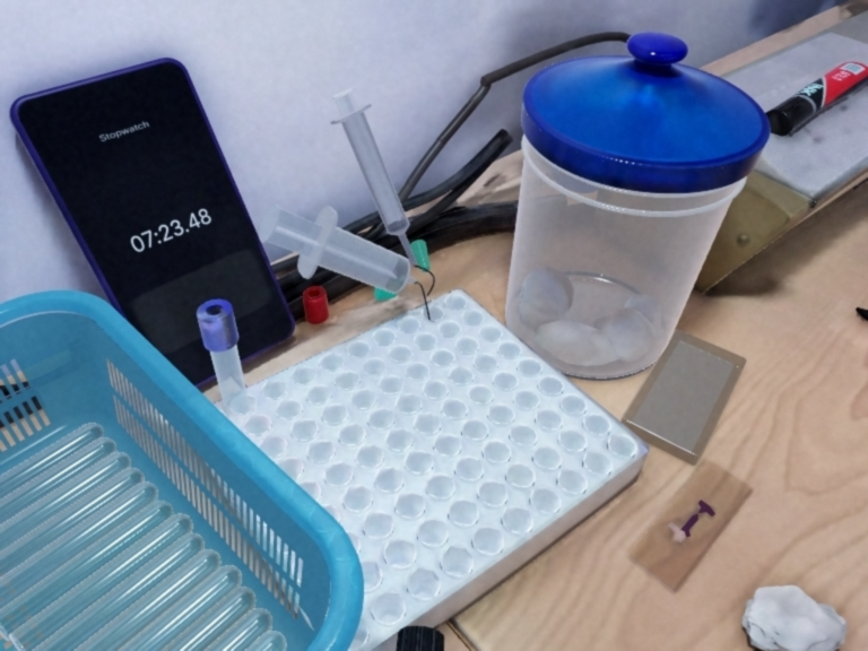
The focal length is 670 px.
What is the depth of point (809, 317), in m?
0.427
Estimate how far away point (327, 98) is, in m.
0.409
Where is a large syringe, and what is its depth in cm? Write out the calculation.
Pixel: (339, 242)
Edge pixels: (261, 223), (410, 273)
Apparent size = √((410 - 261)² + (273 - 223)²) = 157 px
Physical size ≈ 7.8 cm
Depth = focal length · physical size / apparent size = 670 · 7.8 / 157 = 33.3 cm
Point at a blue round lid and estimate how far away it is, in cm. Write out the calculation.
Pixel: (598, 133)
Edge pixels: (522, 105), (767, 118)
Apparent size = √((767 - 522)² + (118 - 105)²) = 245 px
Physical size ≈ 11.2 cm
Depth = focal length · physical size / apparent size = 670 · 11.2 / 245 = 30.6 cm
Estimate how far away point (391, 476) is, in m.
0.310
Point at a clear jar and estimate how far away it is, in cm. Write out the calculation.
Pixel: (570, 245)
Edge pixels: (512, 249), (693, 283)
Apparent size = √((693 - 512)² + (283 - 249)²) = 184 px
Physical size ≈ 9.4 cm
Depth = focal length · physical size / apparent size = 670 · 9.4 / 184 = 34.2 cm
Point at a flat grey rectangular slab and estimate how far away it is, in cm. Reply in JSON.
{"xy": [667, 424], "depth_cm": 34.8}
